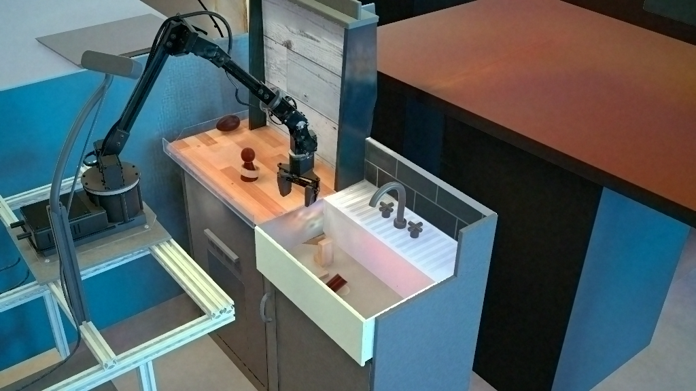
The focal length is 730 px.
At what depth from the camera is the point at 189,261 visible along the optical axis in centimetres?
123.6

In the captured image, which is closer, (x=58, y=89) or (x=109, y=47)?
(x=58, y=89)

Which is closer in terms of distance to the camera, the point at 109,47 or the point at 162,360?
the point at 109,47

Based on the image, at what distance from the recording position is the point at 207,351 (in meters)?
1.887

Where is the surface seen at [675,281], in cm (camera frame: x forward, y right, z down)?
(217.3, 96.9, 25.5)

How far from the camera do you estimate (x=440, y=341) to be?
138.3cm

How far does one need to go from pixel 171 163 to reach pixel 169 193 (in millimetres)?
89

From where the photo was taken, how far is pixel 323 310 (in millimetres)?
1318

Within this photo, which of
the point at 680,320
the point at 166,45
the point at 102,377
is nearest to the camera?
the point at 102,377

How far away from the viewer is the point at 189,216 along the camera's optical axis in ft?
5.747

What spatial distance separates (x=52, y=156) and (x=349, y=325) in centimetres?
79.4

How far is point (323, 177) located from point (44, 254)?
60.1 centimetres

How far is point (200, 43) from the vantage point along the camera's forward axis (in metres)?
1.165

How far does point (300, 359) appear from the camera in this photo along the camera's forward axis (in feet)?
4.984

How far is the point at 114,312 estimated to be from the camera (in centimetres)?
194.4

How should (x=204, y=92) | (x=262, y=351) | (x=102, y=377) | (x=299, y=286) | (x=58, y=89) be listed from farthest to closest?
(x=204, y=92)
(x=262, y=351)
(x=58, y=89)
(x=299, y=286)
(x=102, y=377)

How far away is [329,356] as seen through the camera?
1.408 meters

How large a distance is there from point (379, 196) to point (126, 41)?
0.792m

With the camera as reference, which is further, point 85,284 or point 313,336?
point 85,284

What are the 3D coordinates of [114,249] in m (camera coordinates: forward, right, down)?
(1.244, -0.396, 0.092)

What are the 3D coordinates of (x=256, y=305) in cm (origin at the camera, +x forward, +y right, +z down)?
(160.7, -20.0, 24.0)

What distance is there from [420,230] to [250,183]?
394mm

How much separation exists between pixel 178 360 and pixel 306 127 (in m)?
0.816
